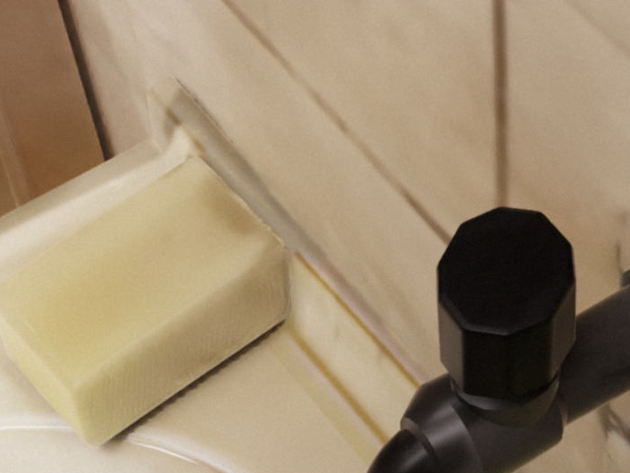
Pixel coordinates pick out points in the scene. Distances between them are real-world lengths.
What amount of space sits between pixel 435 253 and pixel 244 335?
0.135 m

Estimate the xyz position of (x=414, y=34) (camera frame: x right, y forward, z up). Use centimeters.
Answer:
(2.7, 47.6, 5.5)

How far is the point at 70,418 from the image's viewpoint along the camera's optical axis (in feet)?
2.080

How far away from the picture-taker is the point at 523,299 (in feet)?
1.176

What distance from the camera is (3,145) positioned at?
85.3cm

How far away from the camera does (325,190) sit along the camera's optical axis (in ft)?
1.990

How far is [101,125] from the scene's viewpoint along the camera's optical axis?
0.867 m

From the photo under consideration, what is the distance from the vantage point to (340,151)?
0.573 metres

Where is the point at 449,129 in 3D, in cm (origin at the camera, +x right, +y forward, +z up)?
(3.7, 48.5, 3.0)

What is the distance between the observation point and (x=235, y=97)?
64.9cm

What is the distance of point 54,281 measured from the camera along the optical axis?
643mm

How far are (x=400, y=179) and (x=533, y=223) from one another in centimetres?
16.8

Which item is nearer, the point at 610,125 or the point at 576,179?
the point at 610,125

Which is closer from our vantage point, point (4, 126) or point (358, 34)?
point (358, 34)

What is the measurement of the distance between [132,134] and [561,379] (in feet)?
1.486

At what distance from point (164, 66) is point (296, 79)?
0.482ft

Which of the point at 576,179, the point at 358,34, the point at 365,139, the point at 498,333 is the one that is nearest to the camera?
the point at 498,333
